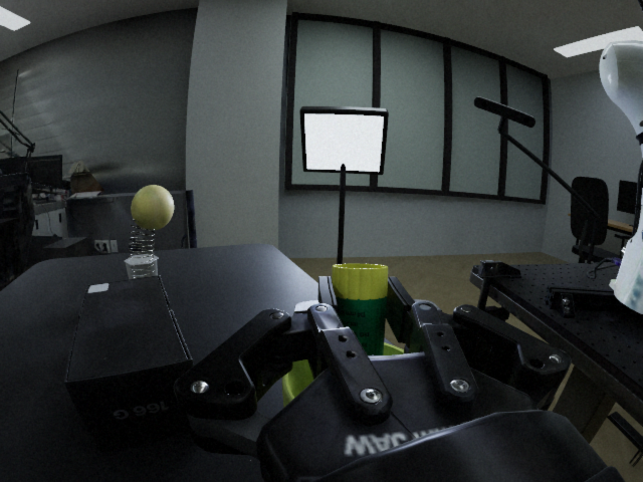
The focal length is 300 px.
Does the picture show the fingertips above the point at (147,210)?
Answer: no
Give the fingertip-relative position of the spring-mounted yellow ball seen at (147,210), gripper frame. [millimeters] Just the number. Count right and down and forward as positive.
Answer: [-270, -12, +253]
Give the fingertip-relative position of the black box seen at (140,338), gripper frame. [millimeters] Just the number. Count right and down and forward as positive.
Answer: [-167, +58, +29]
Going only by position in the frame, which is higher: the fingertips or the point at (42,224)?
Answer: the point at (42,224)
